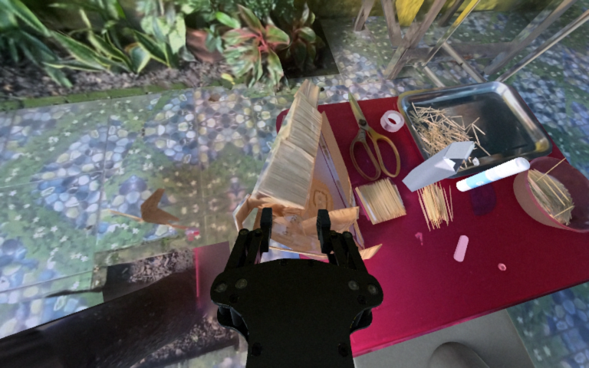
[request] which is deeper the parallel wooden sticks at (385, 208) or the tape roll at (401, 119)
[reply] The tape roll
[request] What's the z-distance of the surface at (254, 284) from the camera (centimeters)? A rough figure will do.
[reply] About 11 cm
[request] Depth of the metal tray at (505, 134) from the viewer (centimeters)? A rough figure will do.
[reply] About 45 cm
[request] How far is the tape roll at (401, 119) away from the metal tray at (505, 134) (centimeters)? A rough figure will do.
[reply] About 25 cm
